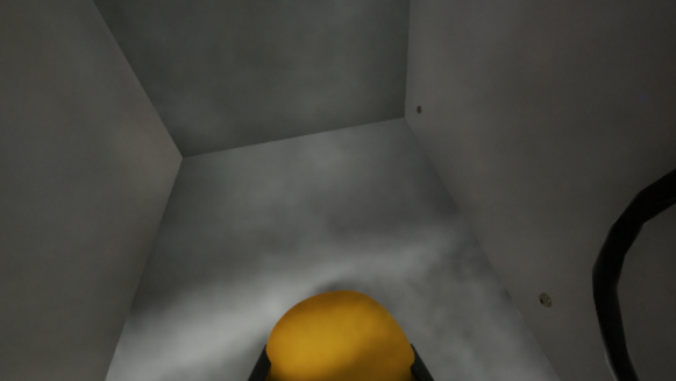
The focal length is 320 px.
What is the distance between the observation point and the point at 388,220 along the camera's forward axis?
0.772ft

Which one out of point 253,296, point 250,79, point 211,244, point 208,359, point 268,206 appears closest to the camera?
point 208,359

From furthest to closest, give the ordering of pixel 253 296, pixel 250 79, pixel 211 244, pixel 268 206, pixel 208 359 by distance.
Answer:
1. pixel 250 79
2. pixel 268 206
3. pixel 211 244
4. pixel 253 296
5. pixel 208 359

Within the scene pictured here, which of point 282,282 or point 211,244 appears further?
point 211,244

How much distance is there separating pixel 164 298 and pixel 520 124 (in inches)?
9.13

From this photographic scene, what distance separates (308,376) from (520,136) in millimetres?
136

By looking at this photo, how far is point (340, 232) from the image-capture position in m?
0.232

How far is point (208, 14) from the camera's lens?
0.784 feet

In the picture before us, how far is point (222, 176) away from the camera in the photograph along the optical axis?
294 millimetres

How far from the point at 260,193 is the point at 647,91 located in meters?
0.238

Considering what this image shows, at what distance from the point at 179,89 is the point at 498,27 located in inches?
9.78

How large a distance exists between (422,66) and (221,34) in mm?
163

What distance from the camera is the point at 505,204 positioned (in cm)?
17.4

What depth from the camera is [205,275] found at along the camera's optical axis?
21.7cm

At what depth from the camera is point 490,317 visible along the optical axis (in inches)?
7.04

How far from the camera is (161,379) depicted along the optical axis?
17.2cm

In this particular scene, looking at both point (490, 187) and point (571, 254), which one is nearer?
point (571, 254)

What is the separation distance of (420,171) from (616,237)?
0.644 feet

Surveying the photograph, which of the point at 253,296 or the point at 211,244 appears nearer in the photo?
the point at 253,296

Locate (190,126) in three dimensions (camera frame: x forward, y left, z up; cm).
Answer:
(30.0, 14.3, 6.2)

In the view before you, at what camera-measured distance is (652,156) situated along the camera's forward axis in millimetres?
94

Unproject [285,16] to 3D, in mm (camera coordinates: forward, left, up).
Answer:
(249, 42, 138)

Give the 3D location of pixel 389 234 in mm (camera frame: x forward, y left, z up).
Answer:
(226, -36, -31)
